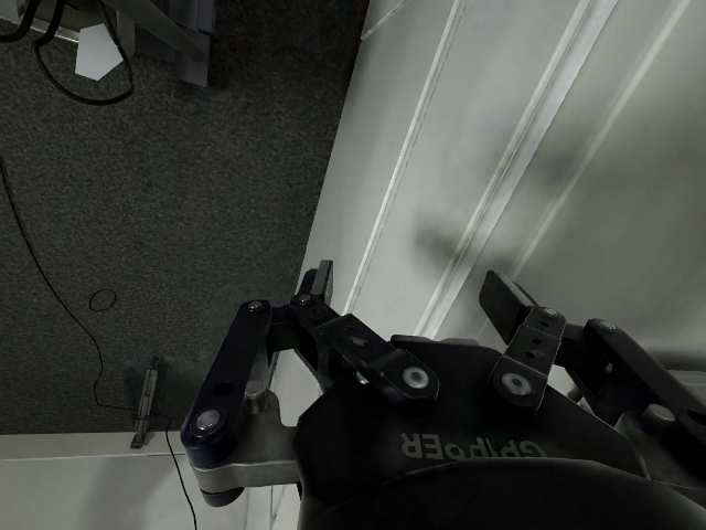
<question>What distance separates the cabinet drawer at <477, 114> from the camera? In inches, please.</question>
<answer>9.7 inches</answer>
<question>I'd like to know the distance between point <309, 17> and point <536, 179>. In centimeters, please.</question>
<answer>91.6 centimeters</answer>
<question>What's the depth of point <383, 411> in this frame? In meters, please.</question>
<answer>0.072 meters</answer>
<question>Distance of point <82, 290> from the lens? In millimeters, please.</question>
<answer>1011 millimeters</answer>
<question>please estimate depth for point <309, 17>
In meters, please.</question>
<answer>0.789 meters</answer>
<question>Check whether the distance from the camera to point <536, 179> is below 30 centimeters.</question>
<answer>Yes</answer>
